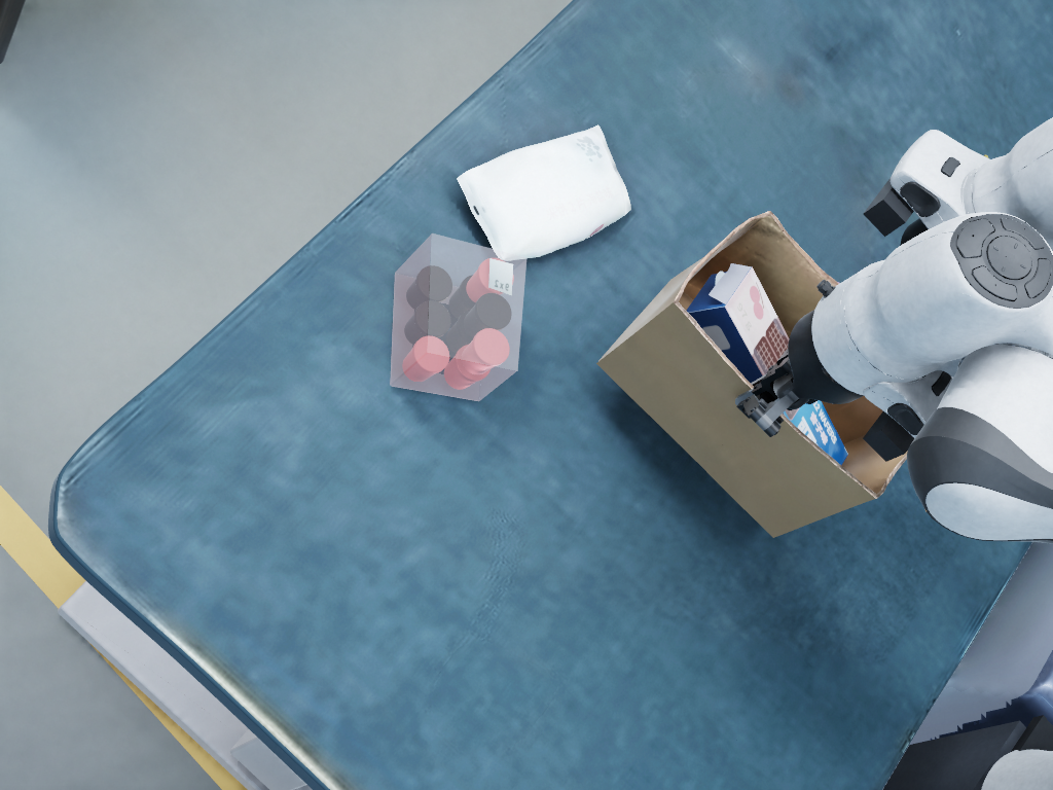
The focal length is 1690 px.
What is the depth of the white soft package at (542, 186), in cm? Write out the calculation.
Physical span: about 9.8 cm
Edges: (526, 147), (568, 245)
Span in the image = sqrt((568 - 526)^2 + (245 - 147)^2) = 107 px
Depth = focal length * physical span / span in the image = 1690 * 9.8 / 107 = 154.8 cm
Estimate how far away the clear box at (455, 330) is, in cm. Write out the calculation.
Physical span: about 13.5 cm
Edges: (450, 395), (463, 240)
Span in the image = sqrt((463 - 450)^2 + (395 - 240)^2) = 156 px
Depth = focal length * physical span / span in the image = 1690 * 13.5 / 156 = 146.2 cm
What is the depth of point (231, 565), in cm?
134.9
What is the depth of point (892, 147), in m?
1.804
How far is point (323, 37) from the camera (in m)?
2.433
